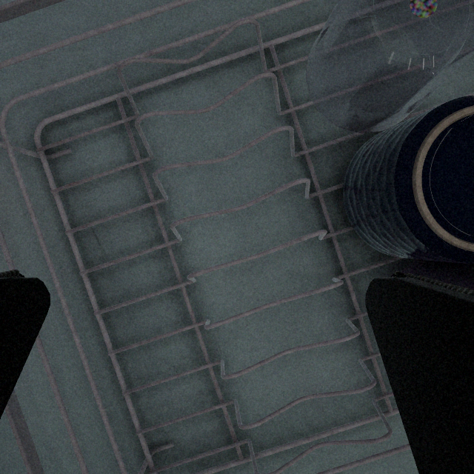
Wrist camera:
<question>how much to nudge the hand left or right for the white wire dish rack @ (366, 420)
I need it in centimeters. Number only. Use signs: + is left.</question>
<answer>-10.2</answer>
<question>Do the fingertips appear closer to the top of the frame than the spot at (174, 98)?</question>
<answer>no</answer>
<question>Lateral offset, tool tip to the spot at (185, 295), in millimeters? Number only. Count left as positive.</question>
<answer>28</answer>
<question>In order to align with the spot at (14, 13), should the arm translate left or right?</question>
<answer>left</answer>
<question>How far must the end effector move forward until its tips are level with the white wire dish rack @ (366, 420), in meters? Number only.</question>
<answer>0.046</answer>
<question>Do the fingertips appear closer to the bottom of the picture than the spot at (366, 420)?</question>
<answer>no</answer>
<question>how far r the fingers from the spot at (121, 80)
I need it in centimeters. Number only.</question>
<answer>17.1</answer>
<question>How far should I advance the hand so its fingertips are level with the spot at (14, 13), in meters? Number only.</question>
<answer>0.136</answer>
